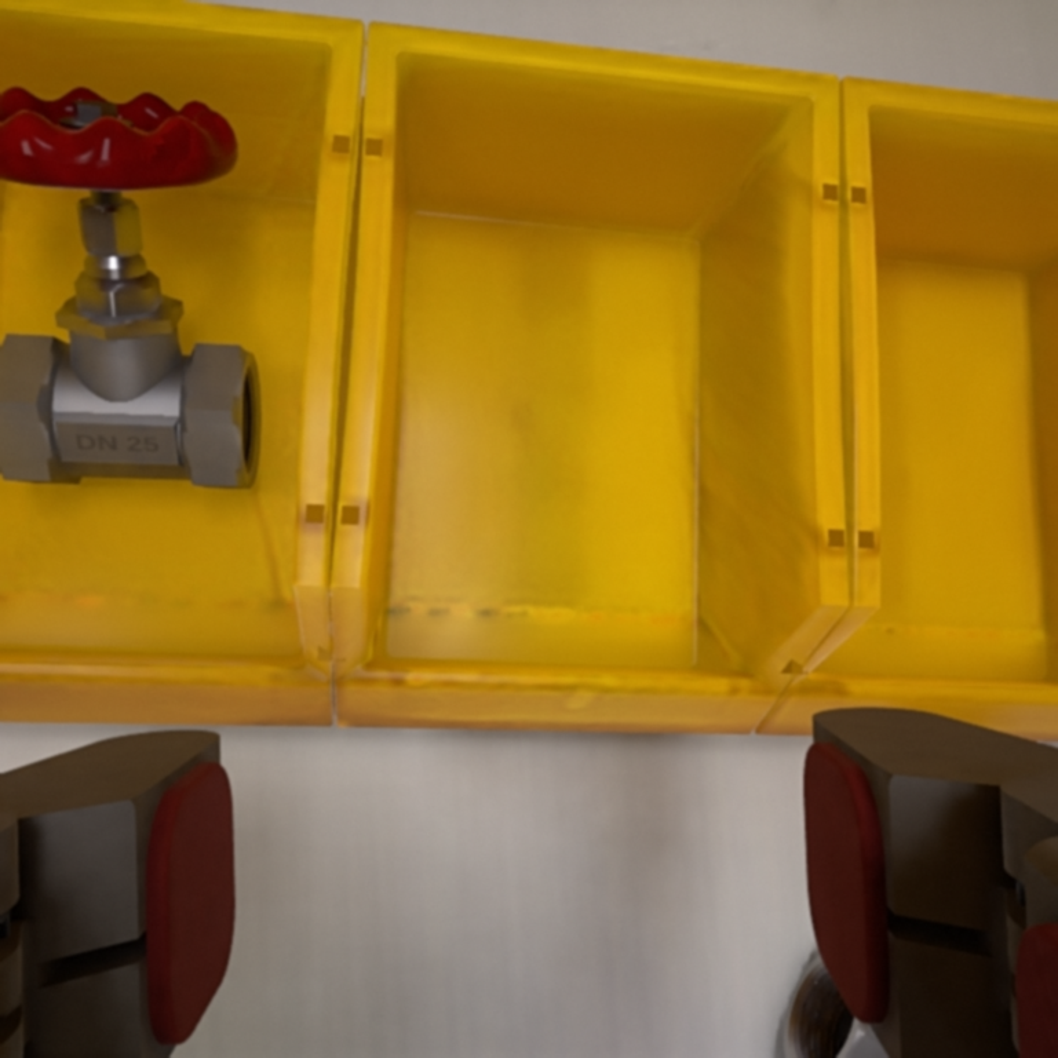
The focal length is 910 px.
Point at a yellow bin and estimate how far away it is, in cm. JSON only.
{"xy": [511, 296], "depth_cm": 29.6}
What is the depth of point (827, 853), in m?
0.122
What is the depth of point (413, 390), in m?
0.287
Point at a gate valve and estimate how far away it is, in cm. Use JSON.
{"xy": [50, 431], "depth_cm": 23.3}
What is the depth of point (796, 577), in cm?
22.8
